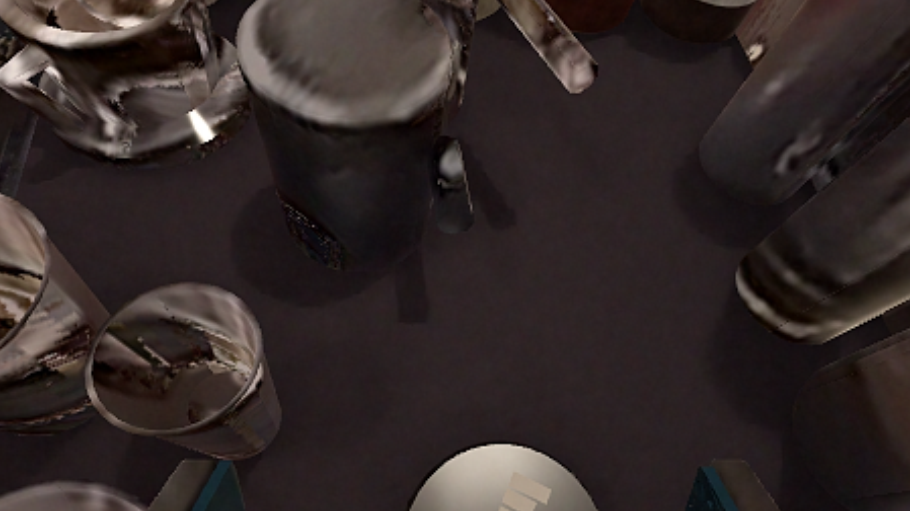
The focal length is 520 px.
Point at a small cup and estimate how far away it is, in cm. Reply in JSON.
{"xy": [177, 382], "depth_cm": 16.7}
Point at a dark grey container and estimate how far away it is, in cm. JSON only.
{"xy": [321, 86], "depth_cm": 15.2}
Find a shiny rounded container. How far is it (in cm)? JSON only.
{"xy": [76, 19], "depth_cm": 21.8}
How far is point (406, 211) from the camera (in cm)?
20.1
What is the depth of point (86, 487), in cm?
13.9
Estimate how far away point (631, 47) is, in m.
0.323
